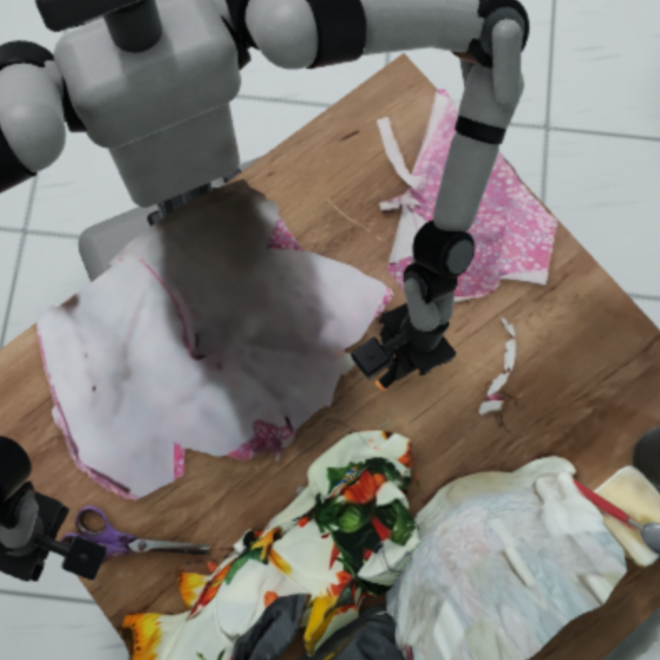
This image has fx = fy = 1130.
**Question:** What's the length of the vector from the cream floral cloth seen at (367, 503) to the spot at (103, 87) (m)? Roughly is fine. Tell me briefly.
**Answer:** Close to 0.7 m.

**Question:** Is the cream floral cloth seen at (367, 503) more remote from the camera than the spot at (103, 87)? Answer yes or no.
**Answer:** yes

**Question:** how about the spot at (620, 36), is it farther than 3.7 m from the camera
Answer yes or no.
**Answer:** no

